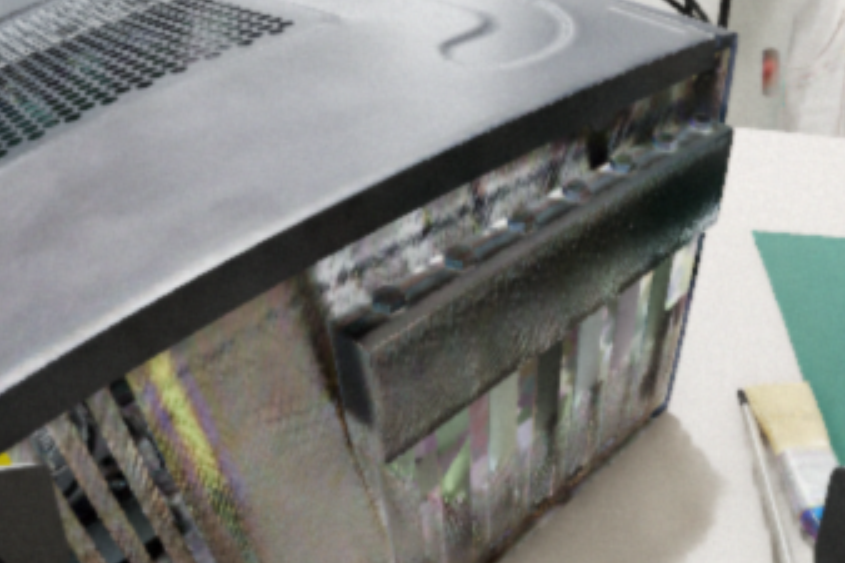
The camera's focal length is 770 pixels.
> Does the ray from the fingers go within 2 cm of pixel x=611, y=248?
no
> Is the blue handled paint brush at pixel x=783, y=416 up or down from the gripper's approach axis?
It's down in the gripper's frame.
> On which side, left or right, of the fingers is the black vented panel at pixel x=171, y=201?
Left for the black vented panel at pixel x=171, y=201.
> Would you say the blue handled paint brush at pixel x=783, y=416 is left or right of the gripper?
I'd say right.
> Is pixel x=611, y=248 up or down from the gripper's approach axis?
It's up in the gripper's frame.
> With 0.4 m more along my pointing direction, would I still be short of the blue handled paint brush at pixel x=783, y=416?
no
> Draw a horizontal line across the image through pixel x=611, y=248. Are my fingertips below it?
Yes.
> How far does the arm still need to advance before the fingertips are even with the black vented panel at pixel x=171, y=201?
0.063 m forward.
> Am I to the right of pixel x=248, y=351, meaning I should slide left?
yes
